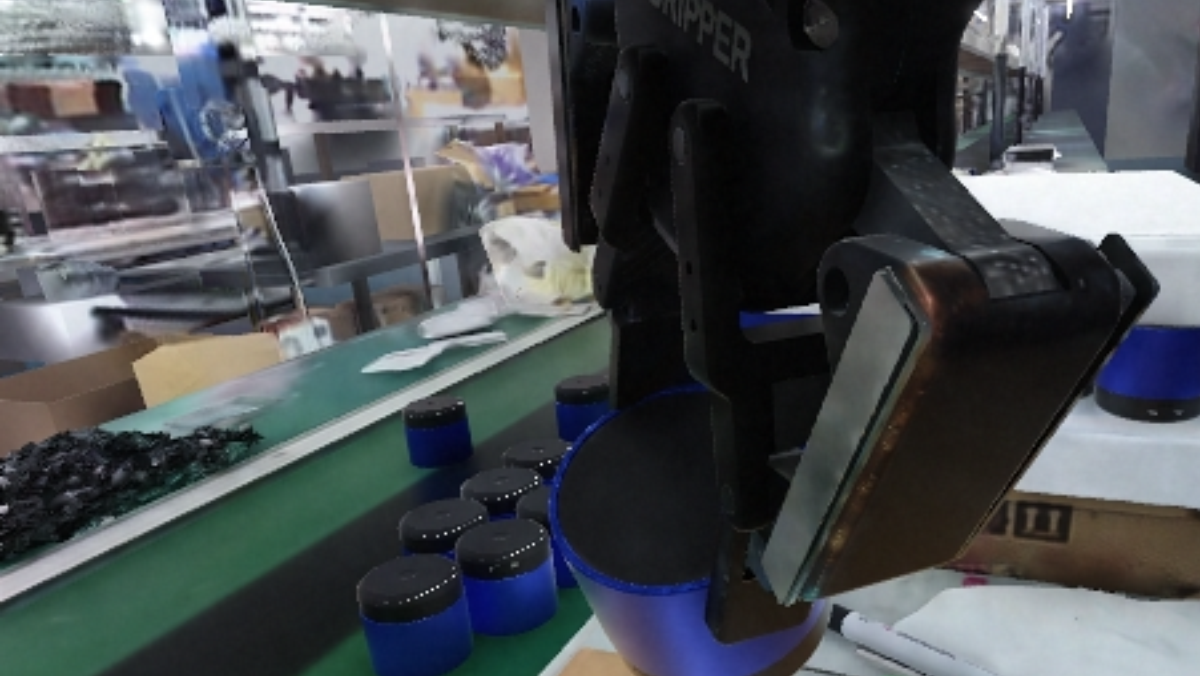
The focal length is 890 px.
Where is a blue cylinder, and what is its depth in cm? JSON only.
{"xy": [1174, 392], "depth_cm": 48.2}
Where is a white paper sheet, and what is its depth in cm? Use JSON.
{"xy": [1145, 648], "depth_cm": 45.8}
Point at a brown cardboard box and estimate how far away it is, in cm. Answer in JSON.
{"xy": [1145, 533], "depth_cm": 50.2}
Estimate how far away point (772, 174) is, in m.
0.12
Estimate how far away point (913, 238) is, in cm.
10.5
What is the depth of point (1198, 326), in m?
0.48
